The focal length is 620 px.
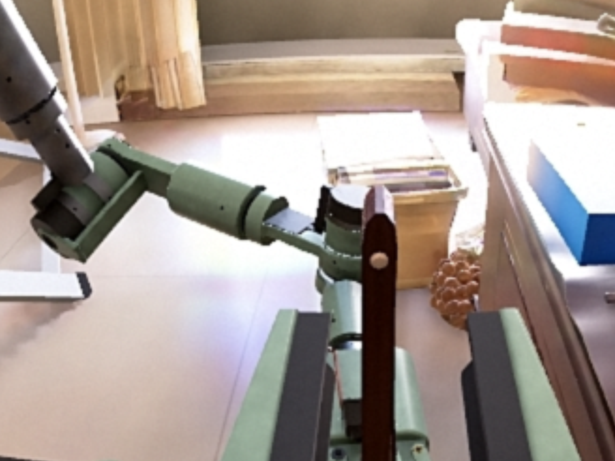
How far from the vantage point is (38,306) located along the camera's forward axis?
1.428 metres

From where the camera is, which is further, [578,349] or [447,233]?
[447,233]

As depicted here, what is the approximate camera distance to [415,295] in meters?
1.352

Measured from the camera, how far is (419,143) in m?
1.397

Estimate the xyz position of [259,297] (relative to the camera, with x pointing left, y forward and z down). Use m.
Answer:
(0.108, 1.392, 0.148)

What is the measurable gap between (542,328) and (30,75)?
0.557 m

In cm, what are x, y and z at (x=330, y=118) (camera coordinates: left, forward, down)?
(-5.6, 155.5, -28.0)

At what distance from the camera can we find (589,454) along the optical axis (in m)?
0.405

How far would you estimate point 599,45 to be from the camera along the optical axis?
3.896ft

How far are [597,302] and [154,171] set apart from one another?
469 millimetres

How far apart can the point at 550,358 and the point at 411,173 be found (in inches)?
30.08

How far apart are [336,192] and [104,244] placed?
1.246 m

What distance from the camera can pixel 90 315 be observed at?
1.377 meters

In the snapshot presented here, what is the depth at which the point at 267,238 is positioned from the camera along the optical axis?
63.4cm

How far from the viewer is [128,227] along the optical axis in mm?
1750
